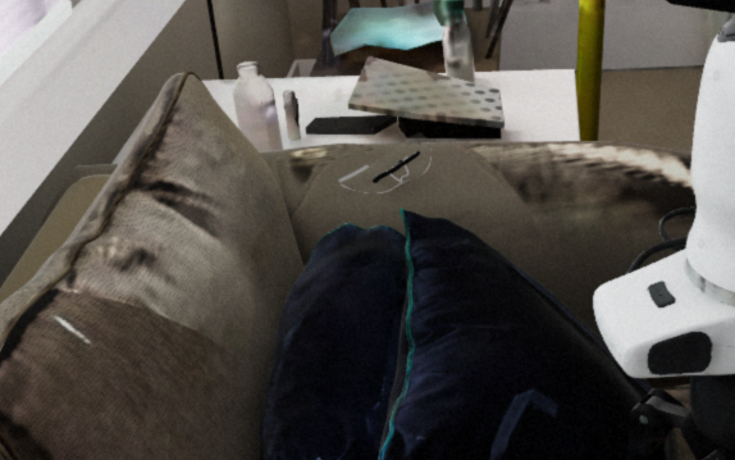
How far away does pixel (x=149, y=335) sit from the point where this was shot (metres)? A rough figure will do. Answer in JSON.
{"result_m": 1.1}
What is the depth value of pixel (x=278, y=288) (metres)? A rough figure will do. Answer in JSON.
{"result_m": 1.3}
does the camera sit more than 0.3m from pixel (x=718, y=141)
Answer in JSON.
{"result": true}
Tell me which of pixel (x=67, y=159) and pixel (x=474, y=246) is more distant from the lens. Answer in JSON.
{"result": "pixel (x=67, y=159)"}
what depth is pixel (x=86, y=324) at
(in metres) A rough figure will do. Answer in JSON.
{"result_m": 1.1}
So how far away from us is pixel (x=263, y=351) in this picture (metres)? A rough figure will do. Answer in JSON.
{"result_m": 1.2}
